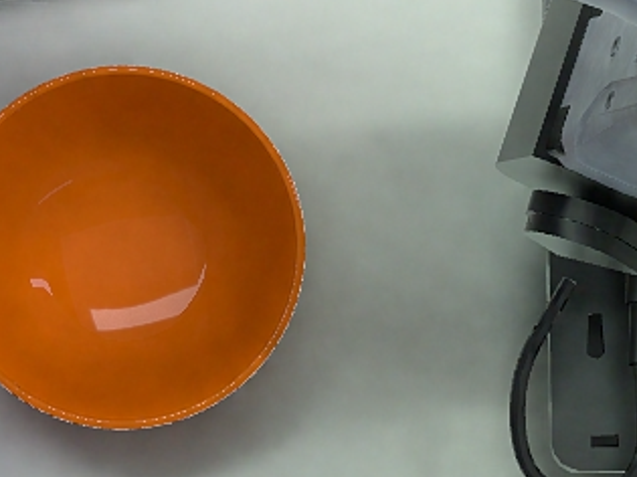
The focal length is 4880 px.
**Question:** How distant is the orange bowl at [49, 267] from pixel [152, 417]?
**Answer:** 0.08 meters

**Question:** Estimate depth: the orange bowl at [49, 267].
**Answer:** 1.62 meters

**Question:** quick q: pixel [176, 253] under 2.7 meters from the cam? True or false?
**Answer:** true

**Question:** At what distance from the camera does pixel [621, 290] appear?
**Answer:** 1.61 meters

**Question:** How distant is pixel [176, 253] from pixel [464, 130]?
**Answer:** 0.11 meters

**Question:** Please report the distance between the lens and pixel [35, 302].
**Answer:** 1.62 meters

